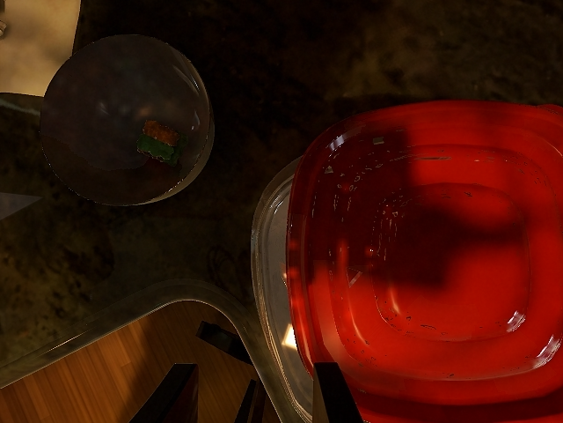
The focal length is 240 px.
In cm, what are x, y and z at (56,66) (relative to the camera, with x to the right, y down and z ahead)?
(-21.9, -14.1, 23.1)

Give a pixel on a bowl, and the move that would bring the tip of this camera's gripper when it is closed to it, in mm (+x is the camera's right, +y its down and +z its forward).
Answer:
[134,83], offset (-118, -162, 133)

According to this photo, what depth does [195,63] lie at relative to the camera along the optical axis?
0.23m

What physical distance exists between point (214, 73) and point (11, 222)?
0.785ft

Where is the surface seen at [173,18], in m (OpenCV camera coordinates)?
(-0.105, -0.188, 0.231)

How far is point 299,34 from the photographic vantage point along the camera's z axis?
226 millimetres

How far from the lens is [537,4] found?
0.22 meters

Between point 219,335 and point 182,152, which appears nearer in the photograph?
point 182,152

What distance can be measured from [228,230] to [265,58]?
0.17 m

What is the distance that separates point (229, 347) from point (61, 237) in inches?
36.72

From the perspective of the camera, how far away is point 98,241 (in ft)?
0.73

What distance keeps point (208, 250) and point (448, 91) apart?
0.867ft

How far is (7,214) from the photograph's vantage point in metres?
0.23

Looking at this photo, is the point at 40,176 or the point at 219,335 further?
the point at 219,335

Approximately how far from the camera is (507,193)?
116mm

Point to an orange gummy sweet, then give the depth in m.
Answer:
[172,137], 0.203 m

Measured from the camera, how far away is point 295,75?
0.22 meters

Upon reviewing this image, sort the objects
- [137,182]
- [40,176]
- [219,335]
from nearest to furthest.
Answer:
[137,182] → [40,176] → [219,335]

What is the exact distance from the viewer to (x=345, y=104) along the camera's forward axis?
0.723ft
